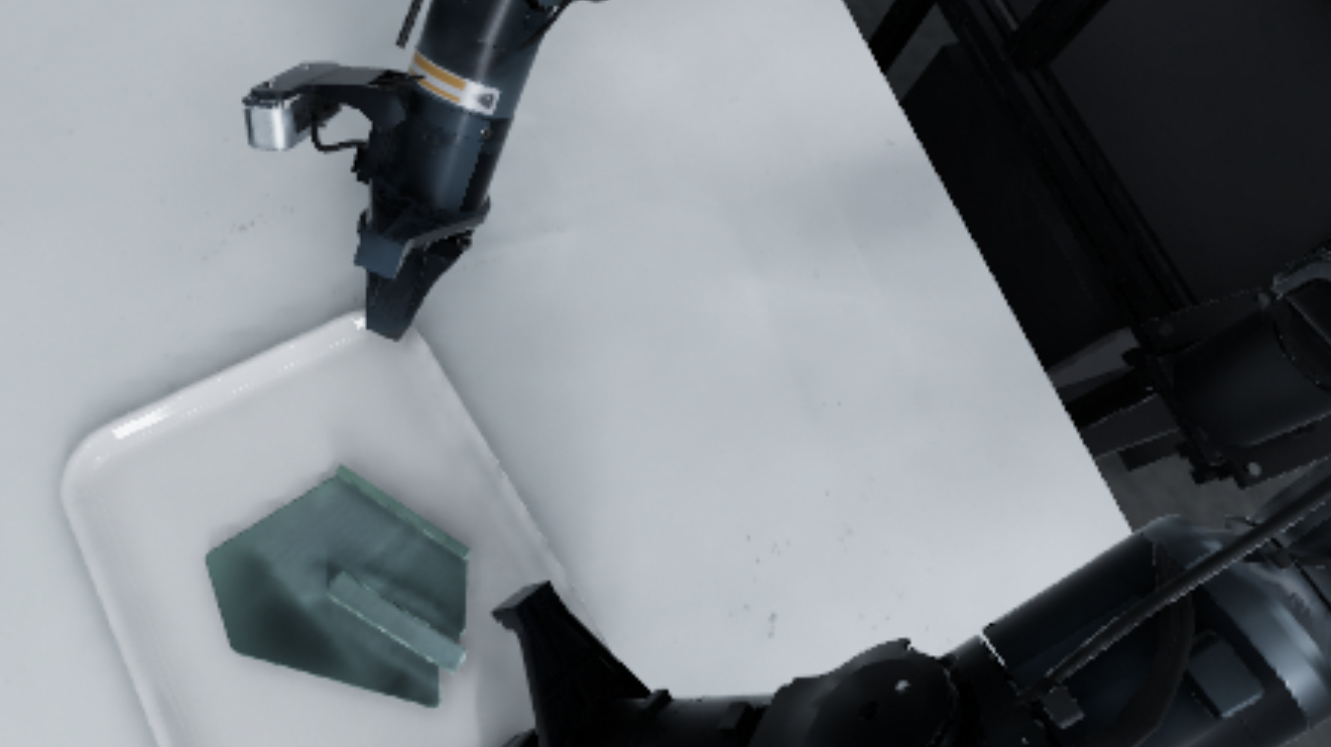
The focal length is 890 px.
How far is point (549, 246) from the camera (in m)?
0.569
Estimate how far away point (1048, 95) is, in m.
0.753
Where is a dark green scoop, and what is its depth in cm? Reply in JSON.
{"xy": [331, 545], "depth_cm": 45.2}
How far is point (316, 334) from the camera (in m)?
0.501
